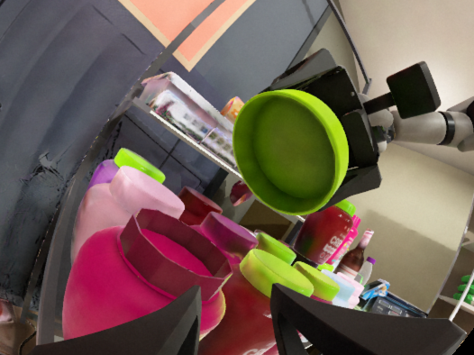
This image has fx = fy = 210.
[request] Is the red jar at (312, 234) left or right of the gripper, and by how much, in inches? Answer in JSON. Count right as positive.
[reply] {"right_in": 7.0}
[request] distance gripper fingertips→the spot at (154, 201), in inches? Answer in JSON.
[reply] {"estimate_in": 5.2}
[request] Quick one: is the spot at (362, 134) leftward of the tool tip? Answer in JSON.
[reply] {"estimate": false}
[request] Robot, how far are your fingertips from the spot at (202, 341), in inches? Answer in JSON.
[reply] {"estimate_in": 5.8}
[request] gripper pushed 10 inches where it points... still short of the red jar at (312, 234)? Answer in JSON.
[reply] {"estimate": true}
